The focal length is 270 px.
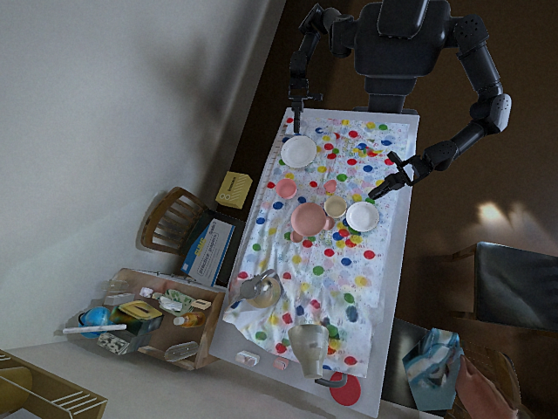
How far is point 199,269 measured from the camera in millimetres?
1733

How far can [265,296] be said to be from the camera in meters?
1.092

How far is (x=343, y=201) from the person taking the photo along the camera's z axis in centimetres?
130.5

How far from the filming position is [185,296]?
1.303m

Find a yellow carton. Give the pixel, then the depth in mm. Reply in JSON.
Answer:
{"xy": [233, 196], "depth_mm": 2192}

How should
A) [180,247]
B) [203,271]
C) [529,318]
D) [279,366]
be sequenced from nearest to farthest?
[279,366]
[529,318]
[203,271]
[180,247]

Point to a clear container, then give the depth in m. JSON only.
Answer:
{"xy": [173, 356], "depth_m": 1.080}

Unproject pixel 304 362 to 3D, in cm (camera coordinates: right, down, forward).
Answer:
(7.8, 46.5, 81.4)

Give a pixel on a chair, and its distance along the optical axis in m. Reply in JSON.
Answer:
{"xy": [488, 396], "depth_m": 1.018}

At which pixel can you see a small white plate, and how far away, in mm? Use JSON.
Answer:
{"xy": [363, 210], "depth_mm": 1296}

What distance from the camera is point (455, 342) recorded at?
48.25 inches

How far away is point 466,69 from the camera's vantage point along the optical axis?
1050 mm

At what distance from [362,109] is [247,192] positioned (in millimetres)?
1122

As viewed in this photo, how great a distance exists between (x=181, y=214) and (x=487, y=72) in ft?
5.522

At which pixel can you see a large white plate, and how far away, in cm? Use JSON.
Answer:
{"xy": [294, 148], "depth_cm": 149.9}

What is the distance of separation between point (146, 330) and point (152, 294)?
21.3 cm

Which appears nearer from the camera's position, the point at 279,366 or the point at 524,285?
the point at 279,366

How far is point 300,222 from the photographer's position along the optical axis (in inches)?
53.30

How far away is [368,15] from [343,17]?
0.103 metres

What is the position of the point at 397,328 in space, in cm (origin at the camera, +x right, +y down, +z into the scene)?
(60.5, 61.0, 137.3)

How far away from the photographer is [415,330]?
135.2 cm

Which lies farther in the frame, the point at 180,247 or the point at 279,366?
the point at 180,247
